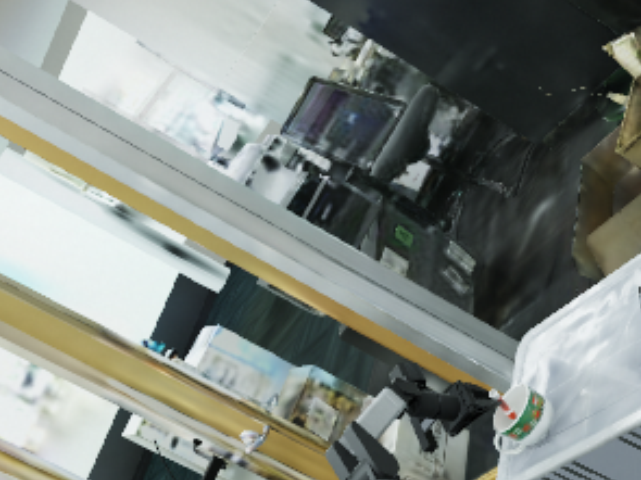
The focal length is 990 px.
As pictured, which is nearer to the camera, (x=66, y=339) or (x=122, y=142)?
(x=122, y=142)

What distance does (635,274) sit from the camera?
2.137 metres

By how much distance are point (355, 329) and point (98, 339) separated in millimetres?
806

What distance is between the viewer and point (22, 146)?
241.5cm

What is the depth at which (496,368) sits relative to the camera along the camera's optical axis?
2.487 m

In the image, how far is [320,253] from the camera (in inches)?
94.72

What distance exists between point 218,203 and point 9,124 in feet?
1.758

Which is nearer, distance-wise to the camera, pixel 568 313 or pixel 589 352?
pixel 589 352

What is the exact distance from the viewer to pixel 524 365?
237.2 cm

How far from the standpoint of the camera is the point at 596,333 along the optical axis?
2170mm

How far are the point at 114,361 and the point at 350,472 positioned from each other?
137.6cm

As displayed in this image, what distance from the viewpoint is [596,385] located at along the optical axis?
205.6 cm

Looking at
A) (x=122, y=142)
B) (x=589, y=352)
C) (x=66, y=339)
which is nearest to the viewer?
(x=589, y=352)

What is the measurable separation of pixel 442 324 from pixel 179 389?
942 mm

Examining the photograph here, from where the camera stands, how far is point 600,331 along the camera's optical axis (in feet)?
7.086

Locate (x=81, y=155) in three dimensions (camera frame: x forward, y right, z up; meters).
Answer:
(2.262, -0.543, 0.192)

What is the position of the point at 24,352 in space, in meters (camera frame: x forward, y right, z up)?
(2.972, -0.888, -0.340)

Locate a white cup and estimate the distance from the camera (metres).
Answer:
(522, 428), 2.088 metres
